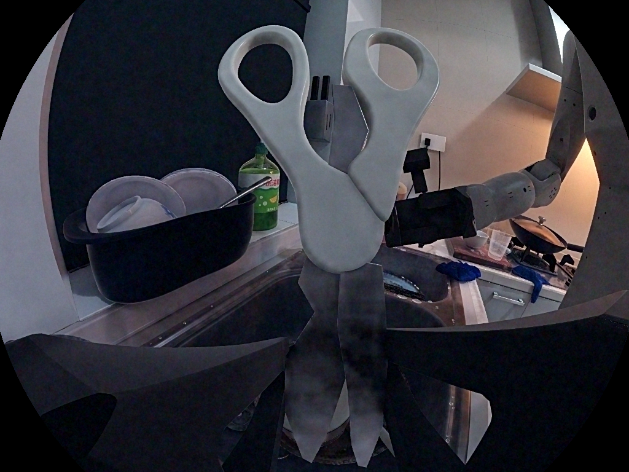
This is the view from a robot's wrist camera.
Estimate the camera's range to the black dish container located at (x=174, y=255).
0.268 meters
Give me the direct distance from the wok located at (x=532, y=240) to the blue cloth located at (x=451, y=267).
0.512 meters
Tell me how far into the scene the clear cups located at (x=499, y=247) sits, measured from the camera.
0.624 meters
Okay, pixel (x=252, y=294) versus the light grey scissors located at (x=357, y=204): which one's closer to the camera?
The light grey scissors located at (x=357, y=204)
Find the depth of the wok located at (x=532, y=240).
0.625 meters
